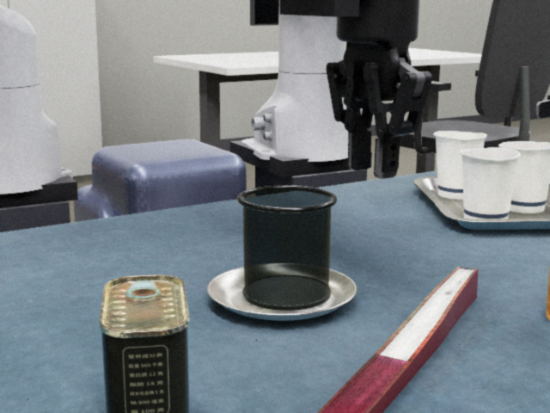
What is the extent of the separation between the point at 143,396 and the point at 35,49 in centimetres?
75.3

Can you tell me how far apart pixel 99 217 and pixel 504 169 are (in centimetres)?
65.4

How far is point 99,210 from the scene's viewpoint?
132.4cm

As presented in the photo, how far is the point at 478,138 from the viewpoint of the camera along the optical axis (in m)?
1.120

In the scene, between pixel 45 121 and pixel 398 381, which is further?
pixel 45 121

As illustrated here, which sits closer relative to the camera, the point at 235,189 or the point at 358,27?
the point at 358,27

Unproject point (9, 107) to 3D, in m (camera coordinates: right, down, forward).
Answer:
(-0.355, -0.132, 1.088)

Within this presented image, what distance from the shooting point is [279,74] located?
1.339m

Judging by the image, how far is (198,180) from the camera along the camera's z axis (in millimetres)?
1283

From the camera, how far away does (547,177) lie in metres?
1.065

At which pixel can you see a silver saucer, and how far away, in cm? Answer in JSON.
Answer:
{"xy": [345, 289], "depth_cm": 77.8}

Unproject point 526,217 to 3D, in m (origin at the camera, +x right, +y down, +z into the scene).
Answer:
(0.327, 0.014, 1.057)

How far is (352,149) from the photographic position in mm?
790

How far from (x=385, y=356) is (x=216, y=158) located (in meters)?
0.739

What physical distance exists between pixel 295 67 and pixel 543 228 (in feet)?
1.615

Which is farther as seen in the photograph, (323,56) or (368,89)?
(323,56)

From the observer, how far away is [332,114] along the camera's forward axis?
1.323 m

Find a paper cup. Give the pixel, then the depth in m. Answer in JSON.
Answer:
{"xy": [487, 173], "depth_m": 0.992}

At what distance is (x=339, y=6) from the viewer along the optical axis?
2.209ft

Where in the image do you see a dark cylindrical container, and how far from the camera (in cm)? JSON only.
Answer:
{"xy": [285, 268], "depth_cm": 72.8}
